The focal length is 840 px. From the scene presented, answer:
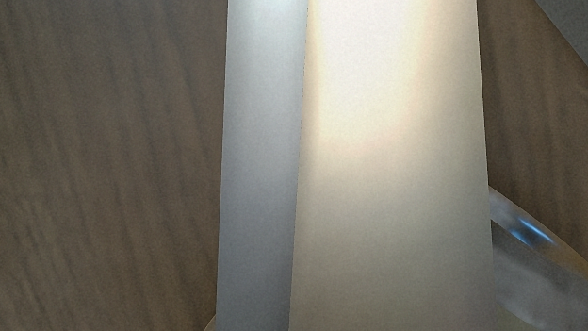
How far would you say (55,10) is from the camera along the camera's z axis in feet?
0.650

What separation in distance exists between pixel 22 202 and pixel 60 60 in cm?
3.9

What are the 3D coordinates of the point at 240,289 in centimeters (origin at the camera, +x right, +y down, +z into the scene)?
(-0.4, 0.9, 6.4)

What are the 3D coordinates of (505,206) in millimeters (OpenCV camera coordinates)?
(50, 10, 202)

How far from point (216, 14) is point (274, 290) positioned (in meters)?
0.143

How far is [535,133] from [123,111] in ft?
0.333

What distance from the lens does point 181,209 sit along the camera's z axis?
21.5 centimetres

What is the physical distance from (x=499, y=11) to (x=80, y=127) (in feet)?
0.343

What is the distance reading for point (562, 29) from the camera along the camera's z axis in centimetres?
19.8

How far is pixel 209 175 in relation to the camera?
212mm

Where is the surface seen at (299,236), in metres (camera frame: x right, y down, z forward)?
(0.000, 0.005, 0.060)

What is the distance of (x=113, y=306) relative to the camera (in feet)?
0.737

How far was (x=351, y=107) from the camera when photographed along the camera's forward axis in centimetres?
5.6

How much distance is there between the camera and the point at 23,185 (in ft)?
0.698

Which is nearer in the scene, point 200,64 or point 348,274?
point 348,274

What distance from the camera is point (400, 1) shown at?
5.3cm

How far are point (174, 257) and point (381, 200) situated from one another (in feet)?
0.549

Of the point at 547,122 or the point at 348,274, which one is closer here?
the point at 348,274

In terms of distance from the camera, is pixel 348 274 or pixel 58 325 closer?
pixel 348 274

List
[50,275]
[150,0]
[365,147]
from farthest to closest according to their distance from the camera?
[50,275] → [150,0] → [365,147]

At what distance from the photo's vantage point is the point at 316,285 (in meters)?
0.061

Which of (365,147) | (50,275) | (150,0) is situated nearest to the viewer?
(365,147)
